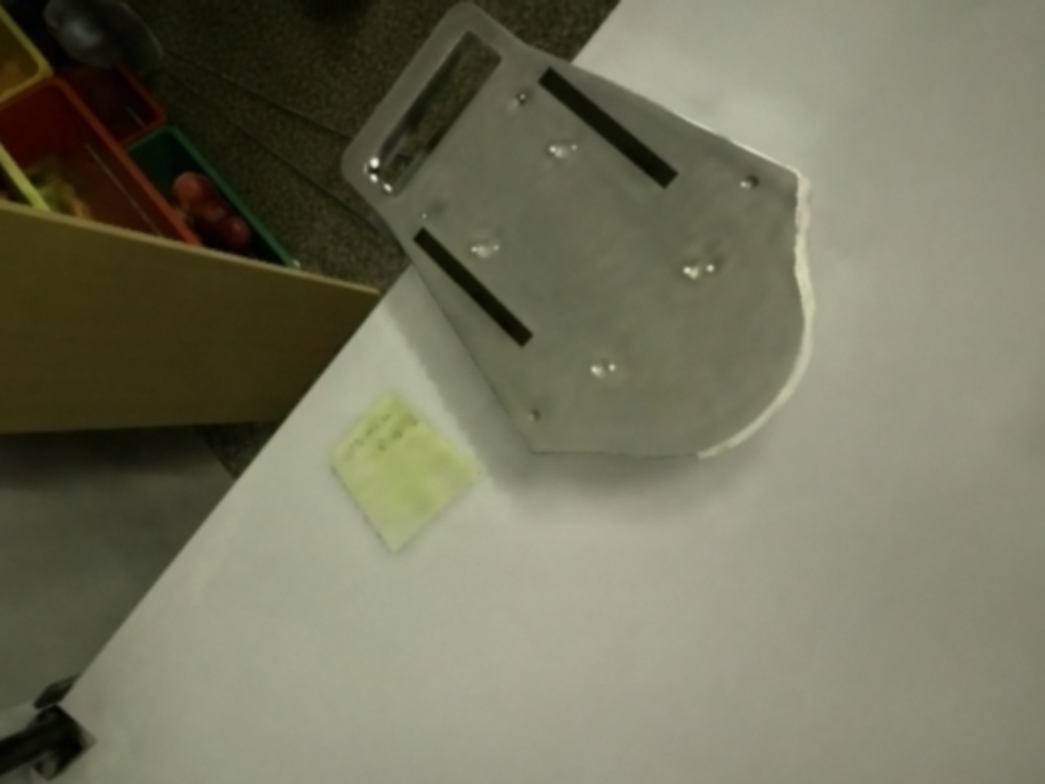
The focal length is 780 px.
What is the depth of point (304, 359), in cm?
121.5
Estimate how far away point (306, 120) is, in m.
1.275
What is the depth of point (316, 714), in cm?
51.8
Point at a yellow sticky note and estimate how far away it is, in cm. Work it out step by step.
Pixel: (393, 454)
Endpoints: (353, 429), (437, 513)
Span in pixels = √((437 − 353)² + (513 − 429)²) = 119 px
True span ≈ 7.7 cm
Distance = focal length × true span ÷ span in pixels = 780 × 7.7 ÷ 119 = 50.5 cm
